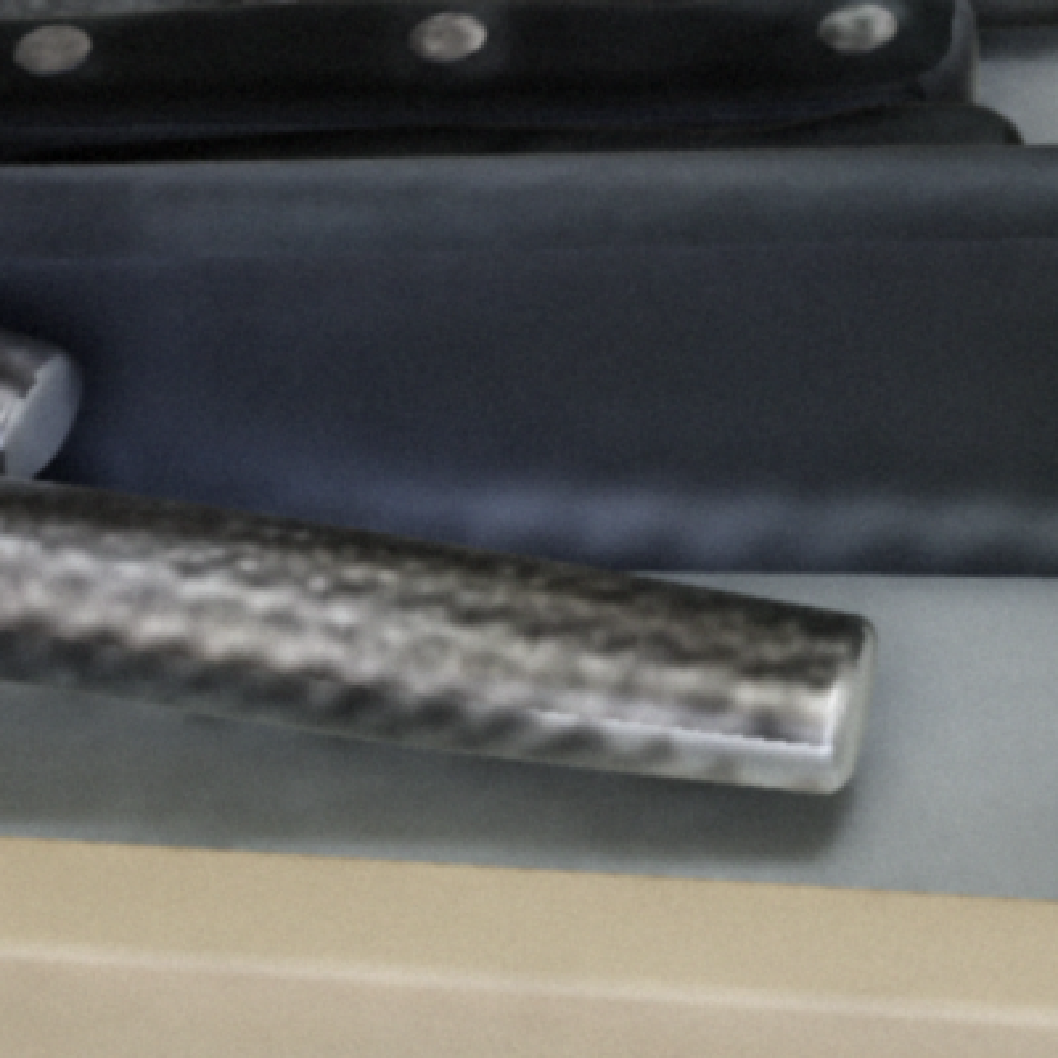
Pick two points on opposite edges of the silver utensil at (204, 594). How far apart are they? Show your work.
Physical size ≈ 1.8 cm
Edges: (187, 711), (218, 508)
Size in pixels = √((218 − 187)² + (711 − 508)²) = 205 px
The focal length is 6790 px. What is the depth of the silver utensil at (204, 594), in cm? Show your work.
Distance = focal length × physical size ÷ size in pixels = 6790 × 1.8 ÷ 205 = 59.6 cm
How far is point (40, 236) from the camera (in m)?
0.609
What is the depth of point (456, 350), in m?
0.603
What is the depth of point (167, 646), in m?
0.582
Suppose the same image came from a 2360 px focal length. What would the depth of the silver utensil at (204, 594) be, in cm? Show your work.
Distance = focal length × physical size ÷ size in pixels = 2360 × 1.8 ÷ 205 = 20.7 cm
